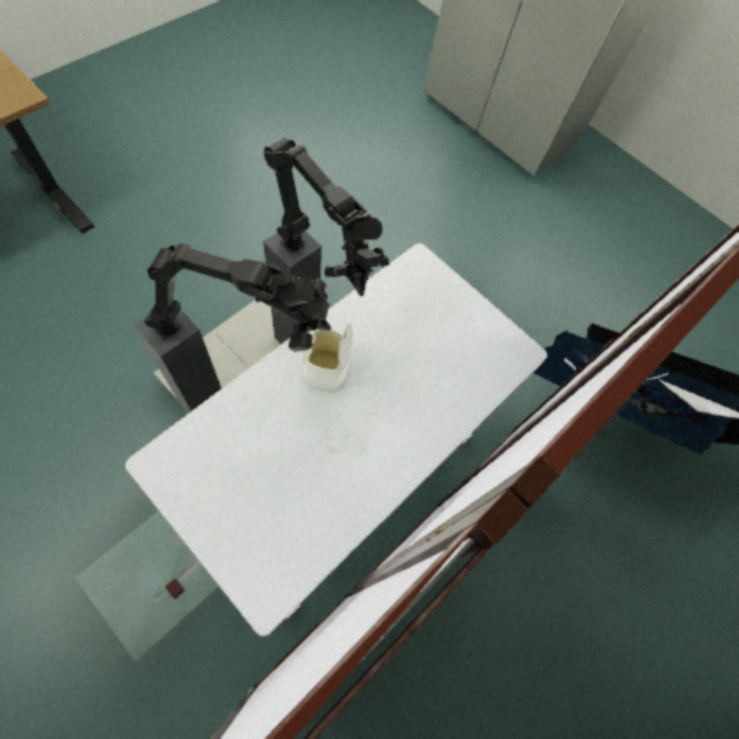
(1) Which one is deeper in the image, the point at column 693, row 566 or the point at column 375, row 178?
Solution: point at column 375, row 178
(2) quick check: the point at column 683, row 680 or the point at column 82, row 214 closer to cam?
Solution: point at column 683, row 680
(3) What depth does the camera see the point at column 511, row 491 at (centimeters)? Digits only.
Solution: 47
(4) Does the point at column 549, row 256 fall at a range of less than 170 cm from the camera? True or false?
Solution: False
